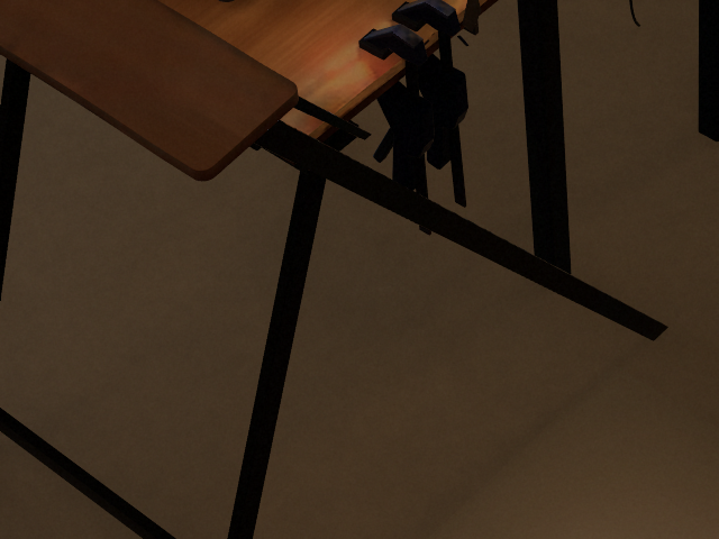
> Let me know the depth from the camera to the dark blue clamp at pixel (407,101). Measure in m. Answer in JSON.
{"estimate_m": 2.51}
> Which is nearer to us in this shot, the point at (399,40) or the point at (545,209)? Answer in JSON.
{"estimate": "point at (399,40)"}
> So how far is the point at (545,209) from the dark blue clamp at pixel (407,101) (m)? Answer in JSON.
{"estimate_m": 0.68}
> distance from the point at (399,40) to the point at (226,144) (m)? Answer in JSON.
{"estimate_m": 0.26}
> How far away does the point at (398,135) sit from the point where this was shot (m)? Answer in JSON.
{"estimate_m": 2.55}
